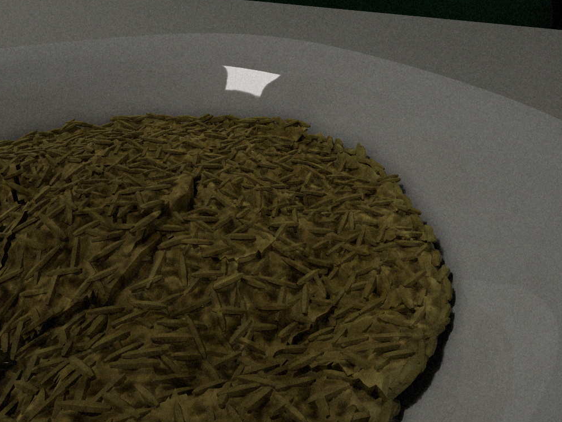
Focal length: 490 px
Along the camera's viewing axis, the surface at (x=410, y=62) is 12.3 inches out.
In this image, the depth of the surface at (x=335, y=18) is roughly 17.5 inches.
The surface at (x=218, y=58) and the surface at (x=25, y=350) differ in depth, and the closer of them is the surface at (x=25, y=350).
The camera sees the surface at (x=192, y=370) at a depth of 3.2 inches.
